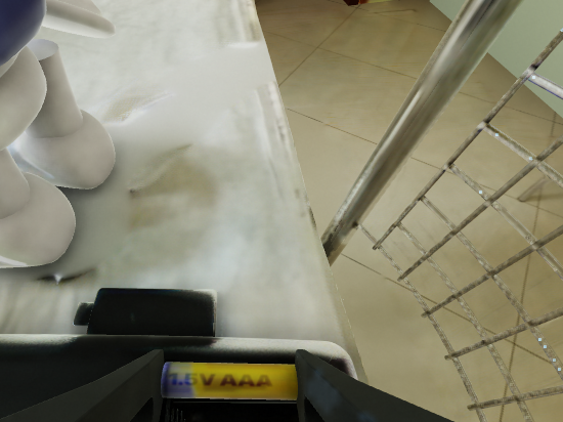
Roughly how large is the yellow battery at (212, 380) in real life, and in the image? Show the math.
Actual span ~ 4.2 cm
Endpoints: (160, 379), (297, 382)
Apparent span = sqrt((297 - 160)**2 + (382 - 379)**2) = 137 px
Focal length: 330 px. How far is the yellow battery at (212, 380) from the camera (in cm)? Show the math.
Distance = focal length * actual span / apparent span = 330 * 4.2 / 137 = 10.1 cm
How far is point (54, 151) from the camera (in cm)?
16.4
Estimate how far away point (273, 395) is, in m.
0.102
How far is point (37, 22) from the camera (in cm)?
10.8
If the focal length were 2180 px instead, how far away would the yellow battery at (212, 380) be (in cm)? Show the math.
Distance = focal length * actual span / apparent span = 2180 * 4.2 / 137 = 66.8 cm
